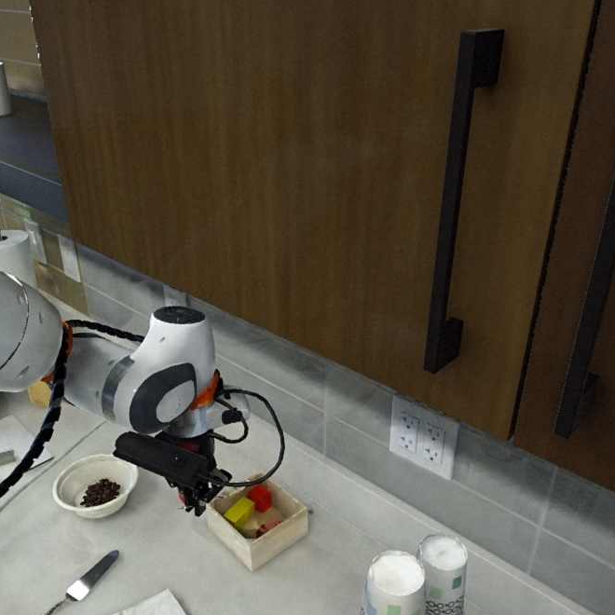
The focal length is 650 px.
depth from camera for point (52, 157)
A rough figure will do.
Answer: 100 centimeters
distance camera the white bowl @ (105, 462)
A rough figure will do.
Answer: 129 centimeters
which one is more distant point (352, 549) or point (408, 119)
Answer: Point (352, 549)
Give me the depth of point (114, 543). A rough figure will do.
Answer: 115 centimeters
Quick one: point (334, 384) nearer the lens than point (592, 102)? Write 1 for yes and 0 for no.
Answer: 0
Tell me how far into the scene point (293, 141) sits, measured from the camera. A rough figure will do.
Answer: 51 centimeters
If you measured straight from point (52, 157) to point (114, 543) with a ruler, what would you get? A rough figure will do.
Answer: 68 centimeters
